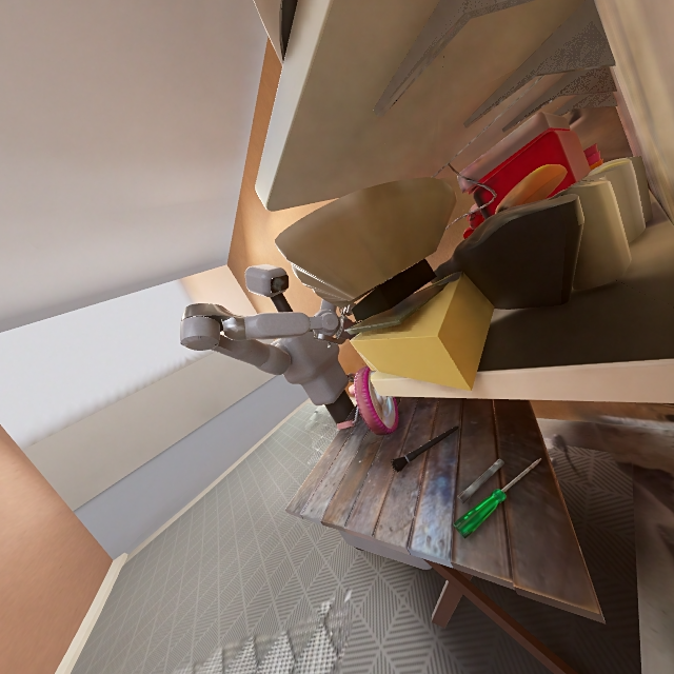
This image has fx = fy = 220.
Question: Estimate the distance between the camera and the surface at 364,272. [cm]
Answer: 24.2

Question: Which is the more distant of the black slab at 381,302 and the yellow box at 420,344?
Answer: black slab

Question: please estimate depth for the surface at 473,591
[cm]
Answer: 57.9

